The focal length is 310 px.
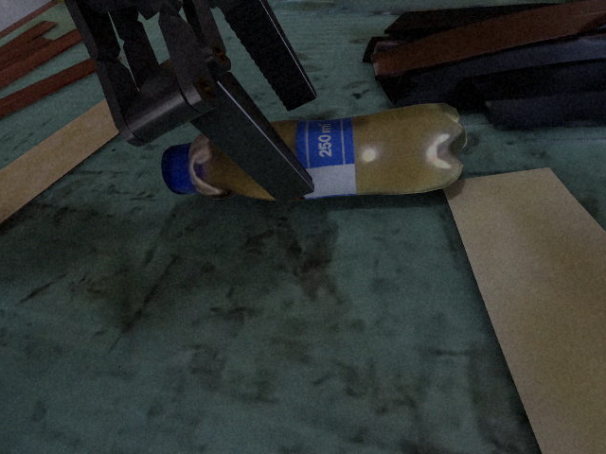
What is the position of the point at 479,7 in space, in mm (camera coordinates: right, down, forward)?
(170, -211, 284)

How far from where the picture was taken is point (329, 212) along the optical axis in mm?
195

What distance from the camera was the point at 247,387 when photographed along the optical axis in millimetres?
145

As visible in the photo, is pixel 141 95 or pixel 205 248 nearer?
pixel 141 95

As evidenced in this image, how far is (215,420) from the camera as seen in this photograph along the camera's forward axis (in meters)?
0.139

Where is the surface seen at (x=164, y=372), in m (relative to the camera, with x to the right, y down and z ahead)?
(-0.068, 0.072, 0.156)

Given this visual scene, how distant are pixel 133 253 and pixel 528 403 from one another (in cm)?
22.2

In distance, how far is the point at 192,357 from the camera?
158mm

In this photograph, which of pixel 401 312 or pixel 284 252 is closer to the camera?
pixel 401 312

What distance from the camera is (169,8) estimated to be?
84 millimetres

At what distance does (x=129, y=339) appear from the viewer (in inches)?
6.67

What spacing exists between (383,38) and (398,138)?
0.672 ft

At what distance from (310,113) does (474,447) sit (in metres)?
0.240

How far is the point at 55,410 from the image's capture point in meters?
0.155

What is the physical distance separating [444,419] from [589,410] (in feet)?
0.171

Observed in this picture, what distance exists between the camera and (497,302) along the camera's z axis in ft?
0.462

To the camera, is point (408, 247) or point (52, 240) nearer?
point (408, 247)
